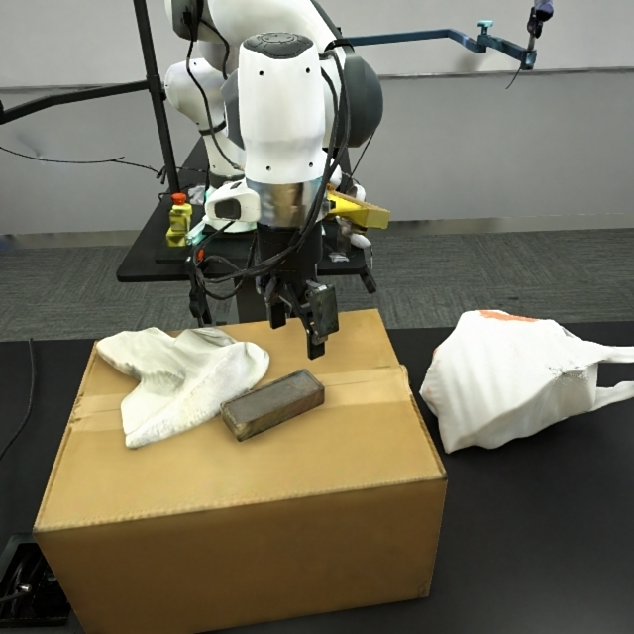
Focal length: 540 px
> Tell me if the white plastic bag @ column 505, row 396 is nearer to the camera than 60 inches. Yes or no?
yes
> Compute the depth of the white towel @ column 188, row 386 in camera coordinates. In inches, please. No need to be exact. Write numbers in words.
twenty-nine inches
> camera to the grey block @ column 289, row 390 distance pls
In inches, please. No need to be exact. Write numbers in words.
twenty-eight inches
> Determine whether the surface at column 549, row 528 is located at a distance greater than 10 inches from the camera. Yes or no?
yes
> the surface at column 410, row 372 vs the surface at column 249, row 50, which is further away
the surface at column 410, row 372
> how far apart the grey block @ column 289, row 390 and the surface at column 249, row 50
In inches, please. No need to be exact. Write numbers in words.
sixteen inches
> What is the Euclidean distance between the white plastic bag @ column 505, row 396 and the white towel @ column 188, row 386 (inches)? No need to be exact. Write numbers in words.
twenty-one inches
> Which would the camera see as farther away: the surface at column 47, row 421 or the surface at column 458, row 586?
the surface at column 47, row 421
